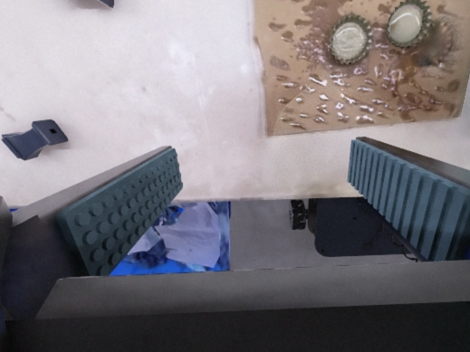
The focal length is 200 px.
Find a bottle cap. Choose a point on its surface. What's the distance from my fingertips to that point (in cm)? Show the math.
Where the fingertips would meet: at (264, 156), depth ≈ 11.6 cm
Bottle cap: at (345, 35), depth ≈ 14.9 cm
Ahead = object depth - fingertip depth = 14.9 - 11.6 = 3.3 cm
Right of the fingertips ≈ 6.0 cm
Down from the fingertips ≈ -9.1 cm
Total distance = √(ahead² + right² + down²) = √(3.3² + 6.0² + (-9.1)²) = 11.4 cm
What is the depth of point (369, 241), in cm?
81.5
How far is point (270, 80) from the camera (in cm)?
16.3
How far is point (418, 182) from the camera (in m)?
0.056
